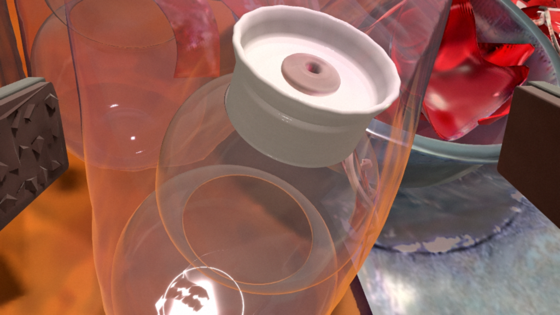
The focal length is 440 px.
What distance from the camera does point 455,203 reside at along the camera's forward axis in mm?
311

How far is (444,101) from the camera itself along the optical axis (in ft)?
1.105

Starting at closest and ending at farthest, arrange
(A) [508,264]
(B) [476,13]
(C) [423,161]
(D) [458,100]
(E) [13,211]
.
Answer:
(E) [13,211], (C) [423,161], (A) [508,264], (D) [458,100], (B) [476,13]

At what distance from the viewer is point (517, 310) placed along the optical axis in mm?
269

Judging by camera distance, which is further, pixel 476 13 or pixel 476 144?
pixel 476 13

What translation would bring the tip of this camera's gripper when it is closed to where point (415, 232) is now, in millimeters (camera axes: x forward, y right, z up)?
(193, 88, -56)

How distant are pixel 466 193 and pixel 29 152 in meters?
0.308

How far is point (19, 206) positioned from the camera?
7.8 cm

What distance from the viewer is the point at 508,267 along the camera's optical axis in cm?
28.9

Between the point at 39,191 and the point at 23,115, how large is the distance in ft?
0.050

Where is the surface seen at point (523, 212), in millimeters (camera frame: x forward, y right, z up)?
(323, 180, -41)

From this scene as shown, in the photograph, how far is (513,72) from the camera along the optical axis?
1.096 ft

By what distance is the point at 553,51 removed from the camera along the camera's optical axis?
338mm

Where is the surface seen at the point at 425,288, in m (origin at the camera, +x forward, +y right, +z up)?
(0.262, 0.088, -0.079)

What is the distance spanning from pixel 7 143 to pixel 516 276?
303mm

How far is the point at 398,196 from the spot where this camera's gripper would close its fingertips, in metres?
0.230

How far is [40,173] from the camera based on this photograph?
3.30 inches

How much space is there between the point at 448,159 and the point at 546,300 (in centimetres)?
13.1

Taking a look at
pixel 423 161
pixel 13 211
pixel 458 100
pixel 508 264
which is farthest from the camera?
pixel 458 100

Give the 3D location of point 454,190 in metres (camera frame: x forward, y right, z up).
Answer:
(0.327, 0.131, -0.025)

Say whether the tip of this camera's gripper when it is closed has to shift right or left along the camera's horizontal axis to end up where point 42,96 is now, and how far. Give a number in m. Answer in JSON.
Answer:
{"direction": "left", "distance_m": 0.048}

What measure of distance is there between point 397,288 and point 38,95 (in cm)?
22.7

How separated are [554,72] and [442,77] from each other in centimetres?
7.7

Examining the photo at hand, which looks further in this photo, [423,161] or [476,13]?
[476,13]

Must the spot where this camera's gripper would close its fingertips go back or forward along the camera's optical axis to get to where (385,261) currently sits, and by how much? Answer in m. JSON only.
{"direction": "forward", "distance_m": 0.174}

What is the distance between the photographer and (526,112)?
85 mm
